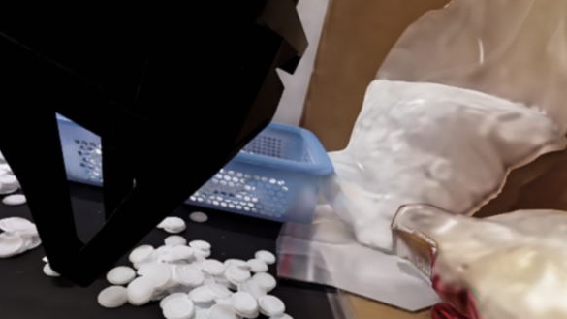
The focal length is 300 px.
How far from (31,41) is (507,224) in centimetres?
23.4

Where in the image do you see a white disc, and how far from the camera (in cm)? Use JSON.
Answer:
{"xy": [242, 298], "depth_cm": 16.5}

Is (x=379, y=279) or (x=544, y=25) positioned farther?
(x=544, y=25)

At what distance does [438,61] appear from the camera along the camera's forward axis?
34.1cm

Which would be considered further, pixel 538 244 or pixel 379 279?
pixel 379 279

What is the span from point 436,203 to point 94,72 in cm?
27.4

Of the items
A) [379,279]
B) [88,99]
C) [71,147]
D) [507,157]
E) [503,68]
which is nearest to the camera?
[88,99]

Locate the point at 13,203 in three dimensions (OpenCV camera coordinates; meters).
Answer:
(-0.202, 0.032, 0.202)

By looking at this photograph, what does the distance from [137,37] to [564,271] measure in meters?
0.20

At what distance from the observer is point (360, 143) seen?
307 millimetres

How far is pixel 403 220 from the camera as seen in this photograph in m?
0.23

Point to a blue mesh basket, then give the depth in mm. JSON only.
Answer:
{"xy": [298, 202], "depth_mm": 267}

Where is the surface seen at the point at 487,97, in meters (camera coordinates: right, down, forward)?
(0.170, -0.052, 0.282)

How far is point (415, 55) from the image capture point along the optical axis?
0.34 meters

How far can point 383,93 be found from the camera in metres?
0.30

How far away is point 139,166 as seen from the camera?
0.06m

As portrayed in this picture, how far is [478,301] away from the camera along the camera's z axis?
6.57 inches

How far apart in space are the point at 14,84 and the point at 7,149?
0.063 feet

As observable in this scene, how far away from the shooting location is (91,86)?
0.05 meters
